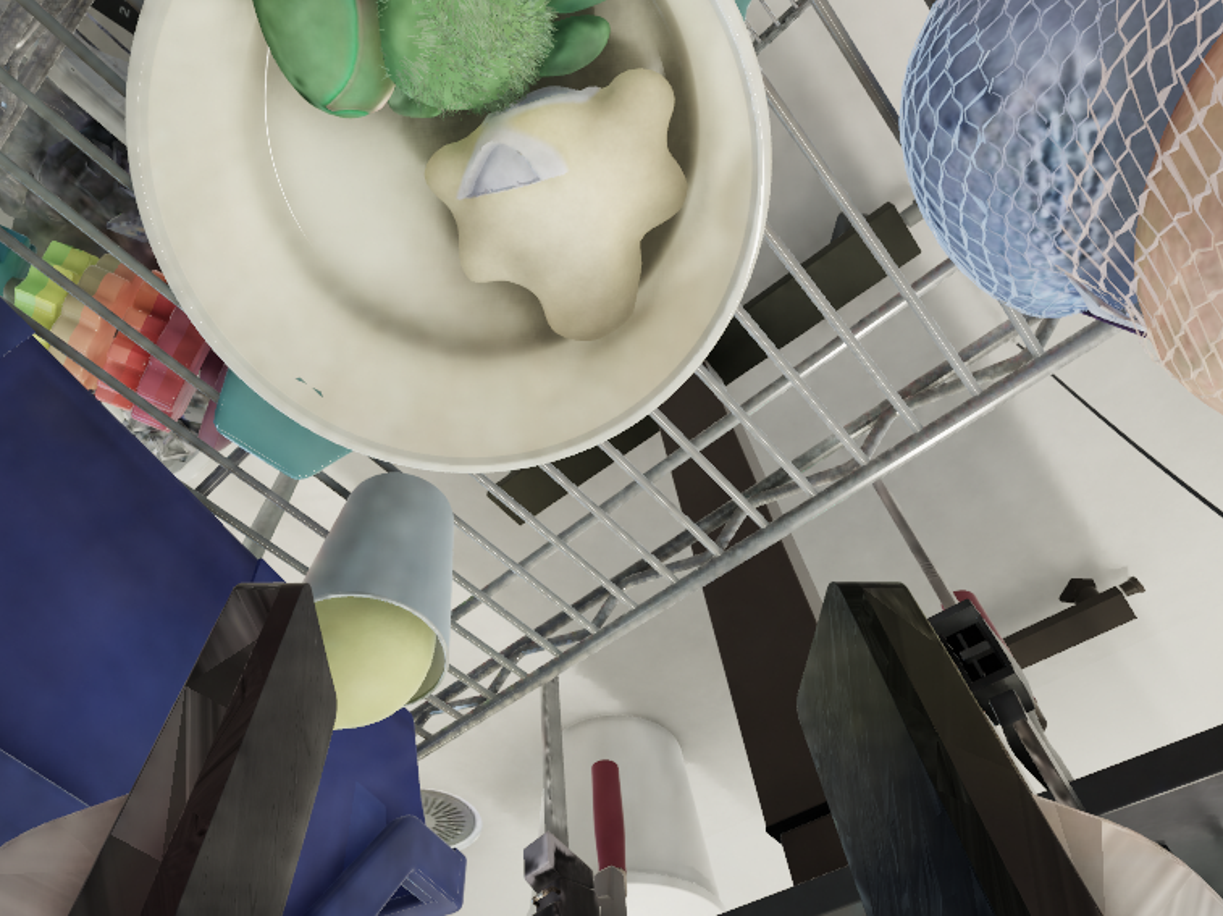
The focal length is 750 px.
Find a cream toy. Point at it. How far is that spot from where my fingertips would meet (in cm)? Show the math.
Where the fingertips would meet: at (566, 615), depth ≈ 9.0 cm
Cream toy: at (529, 163), depth ≈ 17.2 cm
Forward = object depth - fingertip depth = 17.2 - 9.0 = 8.2 cm
Right of the fingertips ≈ -0.5 cm
Down from the fingertips ≈ -8.6 cm
Straight-line distance = sqrt(forward^2 + right^2 + down^2) = sqrt(8.2^2 + (-0.5)^2 + (-8.6)^2) = 11.9 cm
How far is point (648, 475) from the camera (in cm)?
26.2
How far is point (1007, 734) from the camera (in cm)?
32.7
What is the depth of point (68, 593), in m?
0.192
